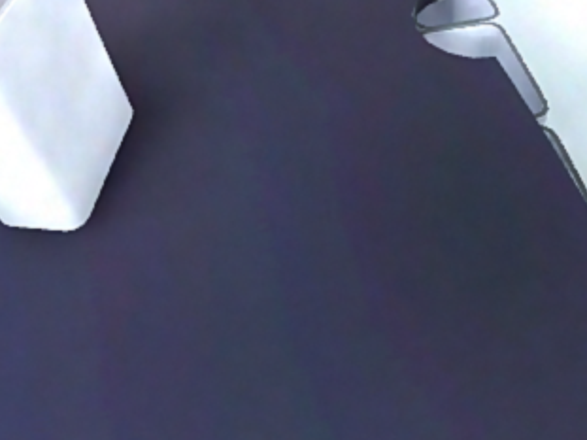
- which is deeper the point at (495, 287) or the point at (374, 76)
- the point at (374, 76)
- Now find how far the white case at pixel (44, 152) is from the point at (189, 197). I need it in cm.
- 3.1 centimetres
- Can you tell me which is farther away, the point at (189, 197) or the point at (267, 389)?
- the point at (189, 197)
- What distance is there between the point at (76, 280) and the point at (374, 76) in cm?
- 7.8 centimetres
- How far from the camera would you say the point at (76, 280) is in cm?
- 11.4 centimetres
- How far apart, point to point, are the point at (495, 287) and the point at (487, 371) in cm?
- 1.5 centimetres
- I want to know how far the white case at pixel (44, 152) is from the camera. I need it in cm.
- 10.5 centimetres
